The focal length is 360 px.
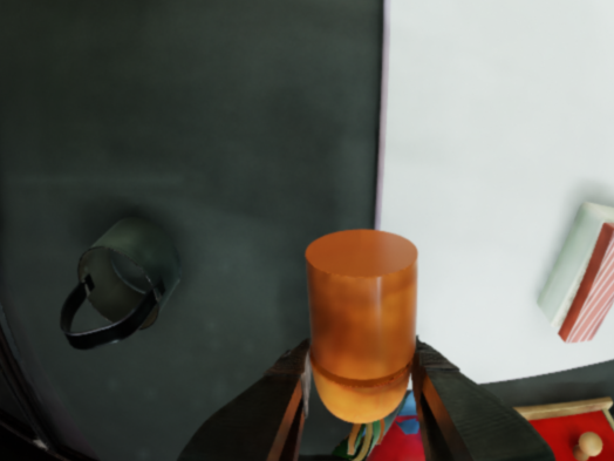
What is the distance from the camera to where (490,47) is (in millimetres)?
131

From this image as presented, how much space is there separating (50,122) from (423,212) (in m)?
0.215

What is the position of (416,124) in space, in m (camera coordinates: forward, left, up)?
(0.152, -0.048, 0.047)

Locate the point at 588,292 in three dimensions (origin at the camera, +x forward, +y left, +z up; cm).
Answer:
(14.9, -14.6, -3.6)

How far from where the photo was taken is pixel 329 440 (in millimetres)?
283

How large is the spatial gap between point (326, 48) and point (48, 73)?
15.8 centimetres

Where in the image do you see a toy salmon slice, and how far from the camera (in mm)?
[608, 246], 135 mm

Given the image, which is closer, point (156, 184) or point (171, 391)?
point (156, 184)

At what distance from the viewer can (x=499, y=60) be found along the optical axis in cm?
13.3

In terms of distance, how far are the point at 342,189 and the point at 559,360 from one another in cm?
21.4

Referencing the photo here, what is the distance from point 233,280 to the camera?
0.208 m

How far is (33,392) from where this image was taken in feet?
1.069

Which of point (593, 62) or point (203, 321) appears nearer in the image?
point (593, 62)

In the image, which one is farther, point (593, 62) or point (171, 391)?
point (171, 391)

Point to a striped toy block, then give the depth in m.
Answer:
(561, 296), 0.166 m

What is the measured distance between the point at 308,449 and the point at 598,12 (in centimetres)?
38.3

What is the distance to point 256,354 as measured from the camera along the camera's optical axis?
236mm

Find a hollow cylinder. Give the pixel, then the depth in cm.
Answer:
[130, 242], 17.4 cm

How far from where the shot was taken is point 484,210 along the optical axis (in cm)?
16.8

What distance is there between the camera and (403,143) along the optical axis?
0.513 feet
